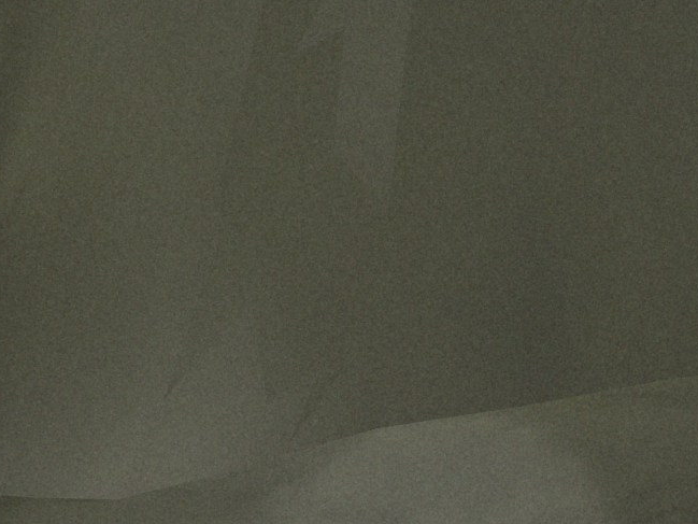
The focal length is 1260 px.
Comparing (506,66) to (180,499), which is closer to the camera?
(180,499)

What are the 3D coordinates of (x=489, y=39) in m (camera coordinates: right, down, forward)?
(0.016, -0.025, 0.142)

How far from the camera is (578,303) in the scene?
0.371 ft

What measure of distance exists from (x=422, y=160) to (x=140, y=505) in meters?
0.058

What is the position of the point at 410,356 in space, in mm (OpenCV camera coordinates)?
(6, 9, 115)

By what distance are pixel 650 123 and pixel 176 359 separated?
0.053 meters

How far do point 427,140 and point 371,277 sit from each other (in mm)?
20

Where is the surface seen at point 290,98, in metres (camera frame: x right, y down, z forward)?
(-0.006, -0.017, 0.129)

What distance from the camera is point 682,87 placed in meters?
0.128

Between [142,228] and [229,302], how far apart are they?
0.037 feet

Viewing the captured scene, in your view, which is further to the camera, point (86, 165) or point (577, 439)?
point (86, 165)

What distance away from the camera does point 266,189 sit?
12.0 cm

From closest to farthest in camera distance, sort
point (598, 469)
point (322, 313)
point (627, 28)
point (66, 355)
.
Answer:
point (598, 469) < point (66, 355) < point (322, 313) < point (627, 28)

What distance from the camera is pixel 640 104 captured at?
127mm

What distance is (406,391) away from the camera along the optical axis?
0.113m

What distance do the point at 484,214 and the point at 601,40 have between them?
0.027m

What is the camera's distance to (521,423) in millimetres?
83

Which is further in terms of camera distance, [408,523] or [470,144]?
[470,144]

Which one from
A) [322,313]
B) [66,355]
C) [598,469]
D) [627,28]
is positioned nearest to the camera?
[598,469]

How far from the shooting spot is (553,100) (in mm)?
134

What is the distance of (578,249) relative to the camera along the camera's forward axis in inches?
4.63

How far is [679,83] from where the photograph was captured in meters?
0.128

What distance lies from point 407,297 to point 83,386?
3.7 centimetres
